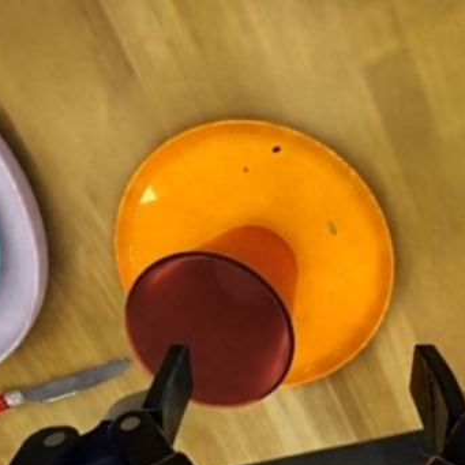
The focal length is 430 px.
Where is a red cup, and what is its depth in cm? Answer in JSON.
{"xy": [222, 330], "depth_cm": 25.2}
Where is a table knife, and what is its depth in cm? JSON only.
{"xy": [96, 377], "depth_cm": 33.1}
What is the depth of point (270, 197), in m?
0.254
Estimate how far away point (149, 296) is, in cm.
20.6
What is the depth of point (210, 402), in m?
0.208
